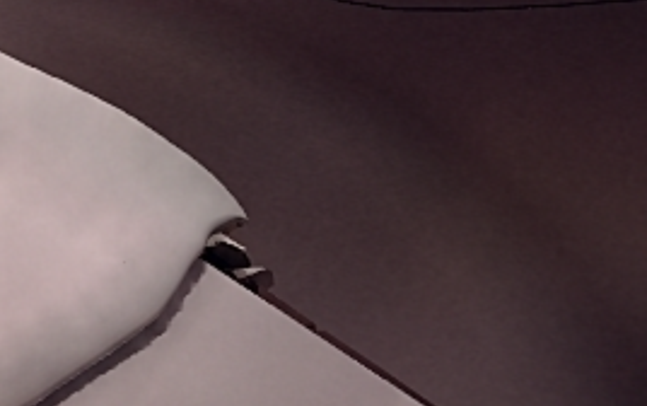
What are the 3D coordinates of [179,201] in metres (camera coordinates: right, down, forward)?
(-0.181, -0.002, 2.094)

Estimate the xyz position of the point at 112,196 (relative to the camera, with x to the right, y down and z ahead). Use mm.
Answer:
(-264, -8, 2071)

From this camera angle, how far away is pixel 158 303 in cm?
193.2

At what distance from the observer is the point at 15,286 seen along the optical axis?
190.5cm

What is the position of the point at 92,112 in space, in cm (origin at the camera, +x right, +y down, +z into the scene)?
(-31.2, -12.3, 225.1)

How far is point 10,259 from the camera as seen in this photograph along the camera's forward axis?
1.945 meters

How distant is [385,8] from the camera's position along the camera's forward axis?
3.522m

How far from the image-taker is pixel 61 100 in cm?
226.1

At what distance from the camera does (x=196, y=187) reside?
7.121 feet

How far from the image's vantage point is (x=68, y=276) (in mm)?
1928

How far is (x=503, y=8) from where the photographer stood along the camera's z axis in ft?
11.671

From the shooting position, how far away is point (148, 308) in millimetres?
1920
